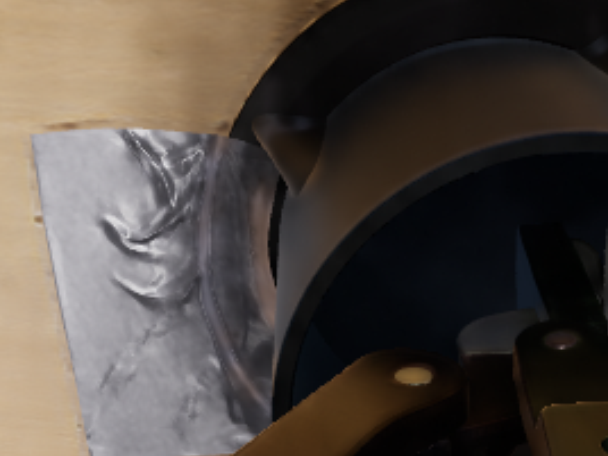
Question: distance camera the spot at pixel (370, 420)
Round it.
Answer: 4 in

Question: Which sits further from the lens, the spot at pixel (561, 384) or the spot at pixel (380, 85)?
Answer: The spot at pixel (380, 85)

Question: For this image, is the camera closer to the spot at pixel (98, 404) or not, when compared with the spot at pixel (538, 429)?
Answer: Nope

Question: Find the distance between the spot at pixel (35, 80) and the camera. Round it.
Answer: 8 in

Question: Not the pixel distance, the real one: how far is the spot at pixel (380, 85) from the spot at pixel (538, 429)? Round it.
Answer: 4 in

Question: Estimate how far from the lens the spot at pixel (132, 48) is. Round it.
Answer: 8 in

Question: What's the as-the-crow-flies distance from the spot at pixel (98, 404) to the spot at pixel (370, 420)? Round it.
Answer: 5 in

